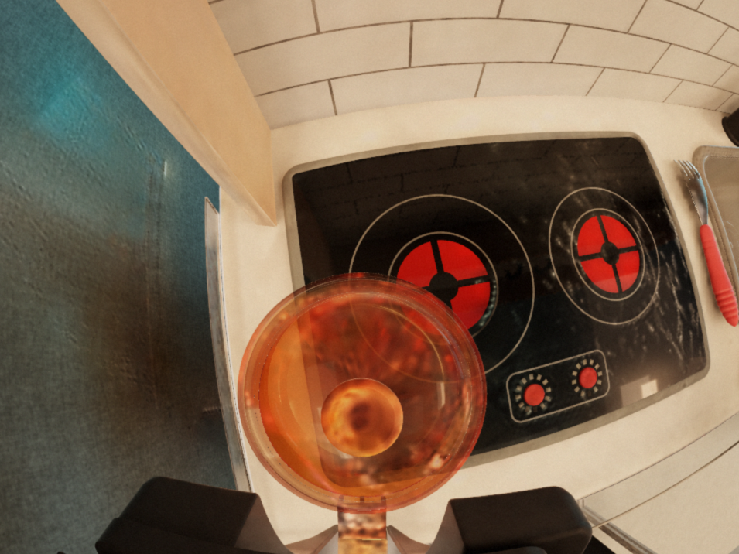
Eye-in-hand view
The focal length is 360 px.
fingertips to the red handled fork (millimetres) ... 284
